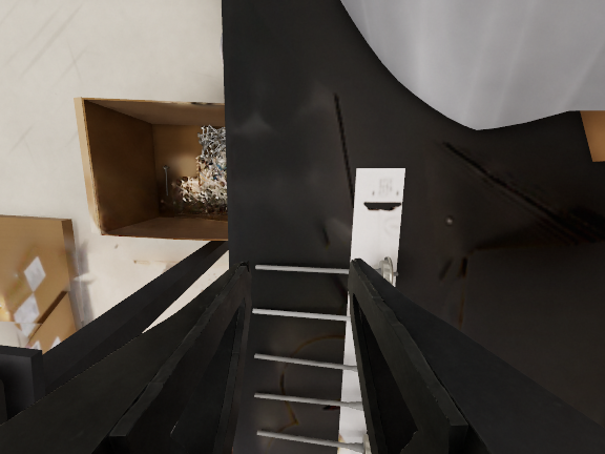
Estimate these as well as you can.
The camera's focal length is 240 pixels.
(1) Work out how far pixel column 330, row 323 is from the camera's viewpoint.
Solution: It's about 26.0 cm away.
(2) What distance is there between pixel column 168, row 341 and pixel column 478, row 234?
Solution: ~27.8 cm
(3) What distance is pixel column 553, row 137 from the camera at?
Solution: It's 22.2 cm away.
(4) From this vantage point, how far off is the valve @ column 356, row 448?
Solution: Around 26.9 cm.
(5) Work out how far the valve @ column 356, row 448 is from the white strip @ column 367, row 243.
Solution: Best guess: 22.9 cm.
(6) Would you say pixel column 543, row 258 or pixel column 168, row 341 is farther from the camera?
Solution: Pixel column 543, row 258 is more distant.
